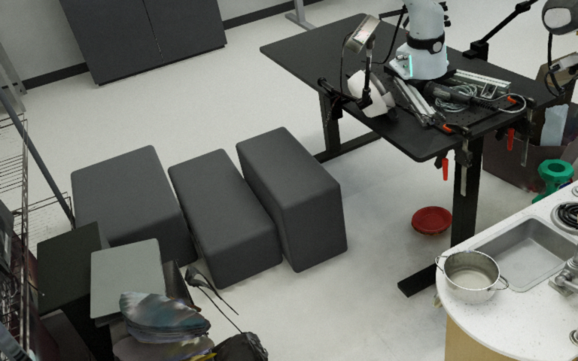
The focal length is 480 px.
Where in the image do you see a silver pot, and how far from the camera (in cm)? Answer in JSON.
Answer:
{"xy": [463, 268], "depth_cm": 124.7}

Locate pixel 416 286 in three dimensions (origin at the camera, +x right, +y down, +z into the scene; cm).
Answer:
(49.9, 41.4, 189.1)

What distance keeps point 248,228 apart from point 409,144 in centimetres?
81.2

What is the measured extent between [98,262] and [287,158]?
0.88 meters

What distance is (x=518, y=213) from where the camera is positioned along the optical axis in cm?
137.7

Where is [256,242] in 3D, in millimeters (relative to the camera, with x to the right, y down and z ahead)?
(-136, 258, 2008)

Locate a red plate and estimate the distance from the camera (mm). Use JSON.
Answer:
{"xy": [423, 216], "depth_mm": 2213}

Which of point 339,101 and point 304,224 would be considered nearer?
point 339,101

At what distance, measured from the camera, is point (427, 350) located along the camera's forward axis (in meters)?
1.71

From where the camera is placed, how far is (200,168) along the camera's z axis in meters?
2.44

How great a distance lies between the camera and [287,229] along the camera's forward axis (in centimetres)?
192.4

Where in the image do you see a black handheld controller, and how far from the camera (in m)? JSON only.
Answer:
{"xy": [454, 95], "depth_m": 1.578}

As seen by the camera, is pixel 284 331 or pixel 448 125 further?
pixel 284 331

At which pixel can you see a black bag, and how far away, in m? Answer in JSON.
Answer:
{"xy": [243, 344], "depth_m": 1.340}

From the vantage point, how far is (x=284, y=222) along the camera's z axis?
1.91 metres

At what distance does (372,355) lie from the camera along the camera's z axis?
1723mm

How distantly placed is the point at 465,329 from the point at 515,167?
137.4cm

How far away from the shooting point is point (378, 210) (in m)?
2.33

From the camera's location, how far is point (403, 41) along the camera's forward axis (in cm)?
212.9

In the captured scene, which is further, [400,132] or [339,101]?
[339,101]

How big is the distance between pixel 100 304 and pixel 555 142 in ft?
6.26
